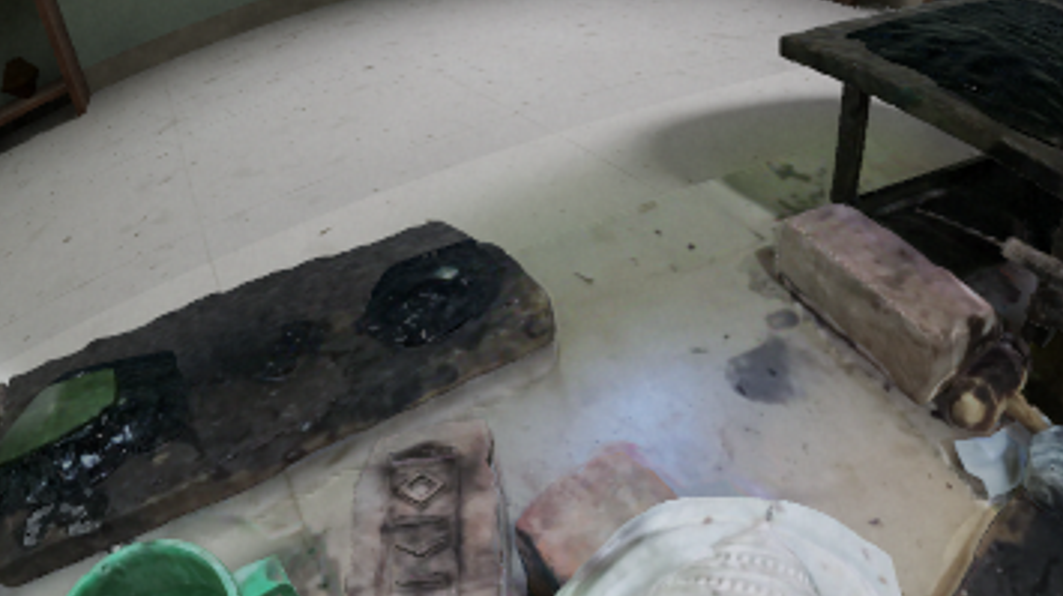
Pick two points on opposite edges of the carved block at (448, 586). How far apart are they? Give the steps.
True size ≈ 11.0 cm
Edge pixels: (344, 590), (505, 584)
Size in the image = √((505 - 344)² + (590 - 584)²) = 161 px
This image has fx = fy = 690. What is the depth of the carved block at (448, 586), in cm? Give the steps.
Depth = focal length × true size / size in the image = 690 × 11.0 / 161 = 47.1 cm
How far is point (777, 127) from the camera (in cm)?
107.3
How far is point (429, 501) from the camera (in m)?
0.506
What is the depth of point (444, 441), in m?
0.539
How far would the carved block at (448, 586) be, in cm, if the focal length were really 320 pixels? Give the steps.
Depth = focal length × true size / size in the image = 320 × 11.0 / 161 = 21.9 cm
